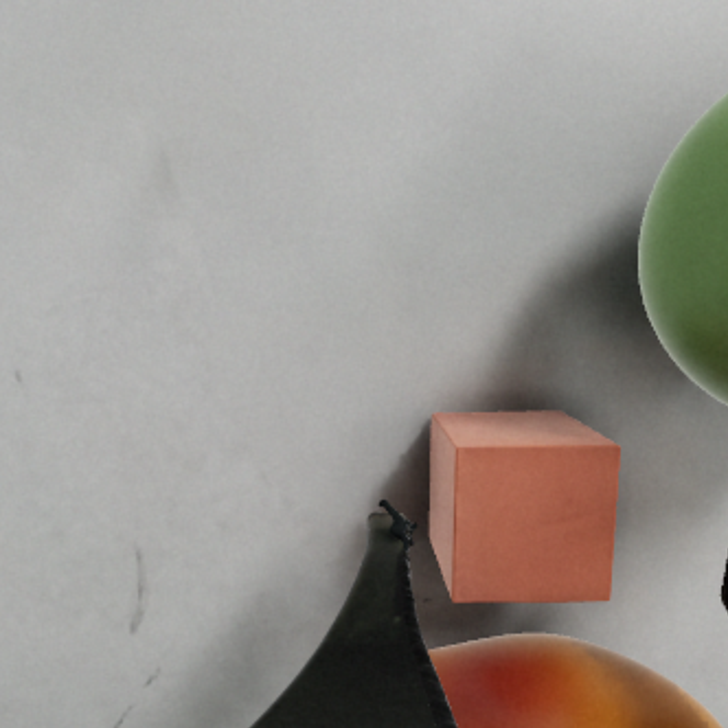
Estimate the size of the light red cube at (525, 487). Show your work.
Real size ≈ 4.6 cm
Endpoints: (525, 412), (525, 602)
Size in the image = 602 − 412 = 190 px
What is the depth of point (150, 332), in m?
0.16
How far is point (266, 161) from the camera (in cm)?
15.0
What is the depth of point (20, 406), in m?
0.16
